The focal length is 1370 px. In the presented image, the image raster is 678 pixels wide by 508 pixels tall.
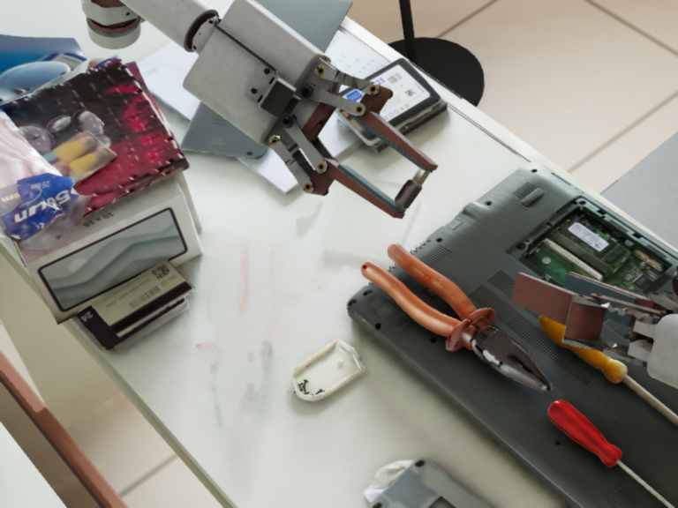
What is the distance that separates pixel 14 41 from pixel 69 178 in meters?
0.306

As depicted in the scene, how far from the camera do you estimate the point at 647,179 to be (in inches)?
72.18

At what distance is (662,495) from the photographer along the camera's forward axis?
43.32 inches

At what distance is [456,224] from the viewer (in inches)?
52.24

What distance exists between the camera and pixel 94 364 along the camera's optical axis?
2.149 metres

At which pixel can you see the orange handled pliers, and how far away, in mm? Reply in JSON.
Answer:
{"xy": [476, 326], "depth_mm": 1206}

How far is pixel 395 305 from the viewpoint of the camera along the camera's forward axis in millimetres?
1264

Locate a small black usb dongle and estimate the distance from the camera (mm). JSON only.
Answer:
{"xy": [408, 196], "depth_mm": 1008}

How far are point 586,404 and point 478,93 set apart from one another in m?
1.441

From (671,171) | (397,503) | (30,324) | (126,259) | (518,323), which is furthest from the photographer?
(30,324)

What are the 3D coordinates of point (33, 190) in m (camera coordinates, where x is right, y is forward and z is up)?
(-0.283, 1.262, 0.058)

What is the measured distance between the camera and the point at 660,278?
125.0cm

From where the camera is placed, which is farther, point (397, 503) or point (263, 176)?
point (263, 176)

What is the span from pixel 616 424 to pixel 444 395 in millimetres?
154

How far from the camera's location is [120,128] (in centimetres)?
135.9

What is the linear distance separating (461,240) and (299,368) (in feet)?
0.657

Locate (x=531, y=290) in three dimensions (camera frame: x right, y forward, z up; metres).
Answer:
(0.127, 0.900, -0.024)

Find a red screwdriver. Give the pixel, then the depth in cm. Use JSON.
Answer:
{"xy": [583, 427], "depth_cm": 112.6}

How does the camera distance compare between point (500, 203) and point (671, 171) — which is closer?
point (500, 203)

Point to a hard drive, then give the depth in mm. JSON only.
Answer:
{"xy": [436, 112], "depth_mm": 1451}

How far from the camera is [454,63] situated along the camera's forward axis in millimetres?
2601
